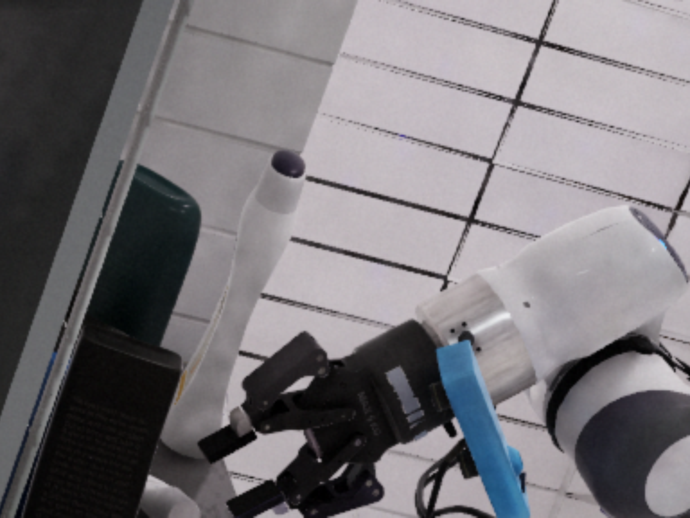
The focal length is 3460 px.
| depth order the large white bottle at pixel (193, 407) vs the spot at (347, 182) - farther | The spot at (347, 182) |
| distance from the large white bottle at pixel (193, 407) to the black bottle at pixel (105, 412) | 0.28 meters |
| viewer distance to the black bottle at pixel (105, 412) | 2.18 meters |
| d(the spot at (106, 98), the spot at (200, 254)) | 0.58 meters |
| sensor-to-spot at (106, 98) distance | 2.06 meters |
